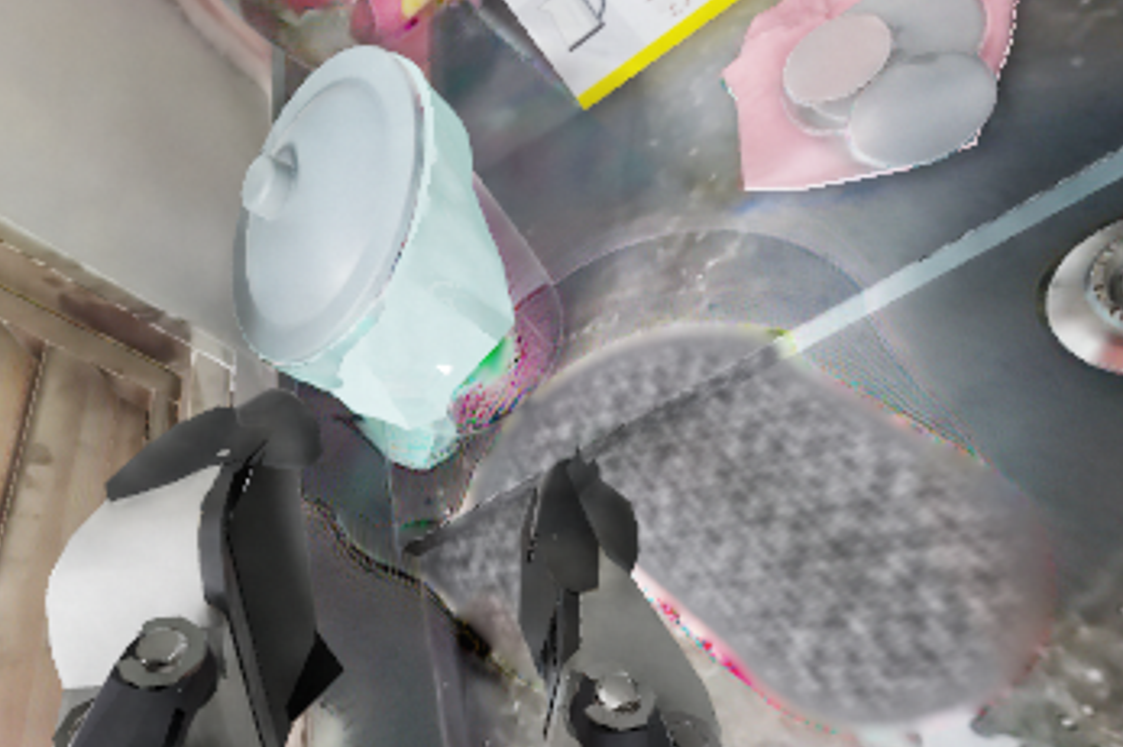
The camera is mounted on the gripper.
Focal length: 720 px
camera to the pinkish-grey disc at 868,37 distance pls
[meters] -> 0.415 m
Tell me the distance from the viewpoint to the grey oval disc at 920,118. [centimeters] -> 38.4 cm
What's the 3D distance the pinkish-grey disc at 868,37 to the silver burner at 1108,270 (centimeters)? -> 19.1 cm
